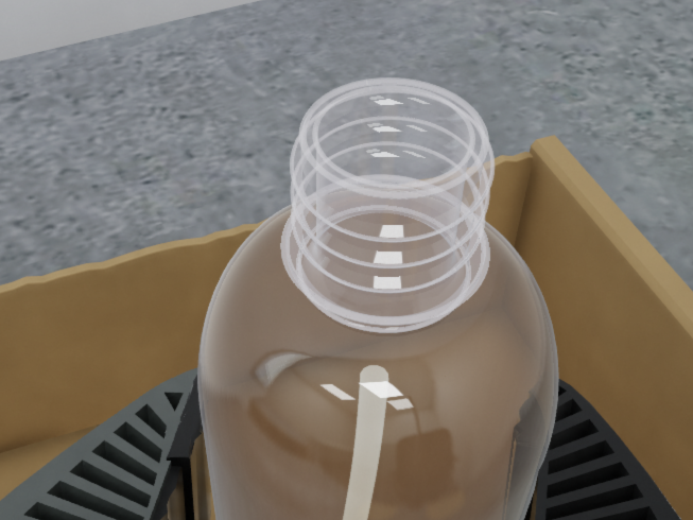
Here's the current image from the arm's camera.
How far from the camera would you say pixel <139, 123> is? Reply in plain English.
The estimated depth of pixel <139, 123> from the camera is 25.5 centimeters.
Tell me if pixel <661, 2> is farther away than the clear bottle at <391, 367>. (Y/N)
Y.
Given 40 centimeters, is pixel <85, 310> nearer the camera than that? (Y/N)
Y.
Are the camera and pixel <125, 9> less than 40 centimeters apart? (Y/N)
Y.
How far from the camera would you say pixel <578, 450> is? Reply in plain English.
Along the camera's viewing axis, pixel <578, 450> is 9.9 centimeters out.
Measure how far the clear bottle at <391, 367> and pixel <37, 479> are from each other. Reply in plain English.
In the real scene, the clear bottle at <391, 367> and pixel <37, 479> are separated by 3.7 centimeters, point to point.
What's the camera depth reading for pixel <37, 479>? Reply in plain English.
The image puts pixel <37, 479> at a depth of 9.1 centimeters.
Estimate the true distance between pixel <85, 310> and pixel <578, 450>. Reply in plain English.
The distance separating pixel <85, 310> and pixel <578, 450> is roughly 9.4 centimeters.
